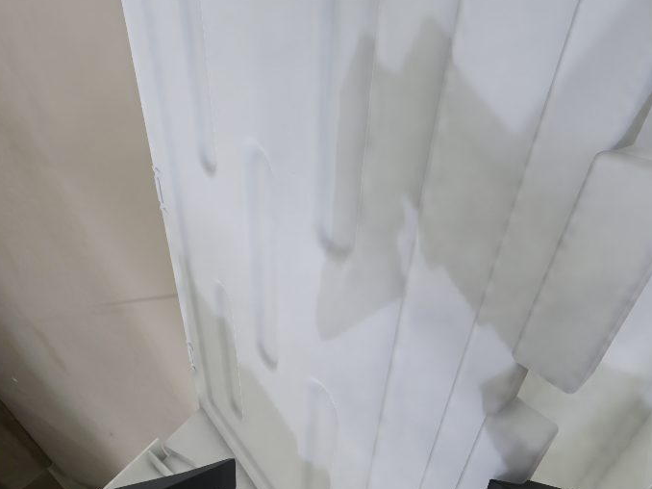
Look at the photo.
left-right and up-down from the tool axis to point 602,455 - right: 6.7 inches, then down: 1.8 inches
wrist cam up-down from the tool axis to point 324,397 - up: 0.6 inches
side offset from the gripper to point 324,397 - left: 0.5 inches
